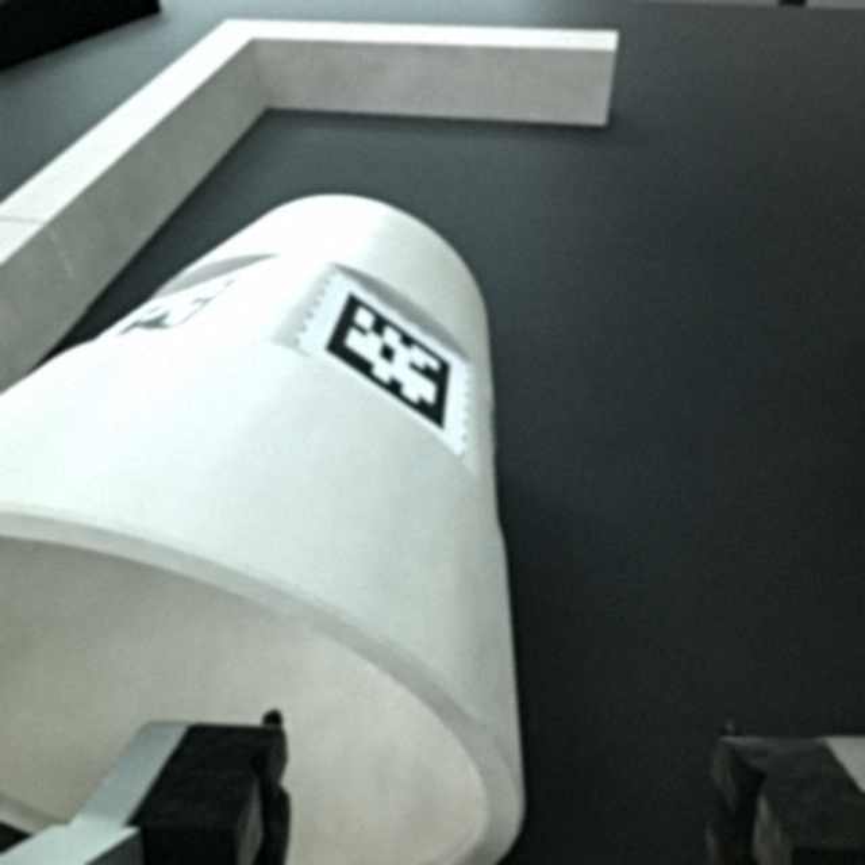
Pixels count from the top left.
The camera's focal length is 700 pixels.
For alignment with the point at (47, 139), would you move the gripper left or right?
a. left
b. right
a
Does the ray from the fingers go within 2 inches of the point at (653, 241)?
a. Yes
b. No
b
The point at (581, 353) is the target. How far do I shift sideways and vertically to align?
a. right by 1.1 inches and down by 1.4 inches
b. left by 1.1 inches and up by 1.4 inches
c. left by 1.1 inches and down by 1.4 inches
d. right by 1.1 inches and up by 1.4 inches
d
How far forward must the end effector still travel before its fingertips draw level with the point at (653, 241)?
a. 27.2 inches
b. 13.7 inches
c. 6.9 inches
c
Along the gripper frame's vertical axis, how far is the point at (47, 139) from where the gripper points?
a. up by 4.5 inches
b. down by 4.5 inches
a
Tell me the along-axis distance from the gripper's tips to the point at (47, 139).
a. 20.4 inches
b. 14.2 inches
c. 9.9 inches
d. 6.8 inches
c
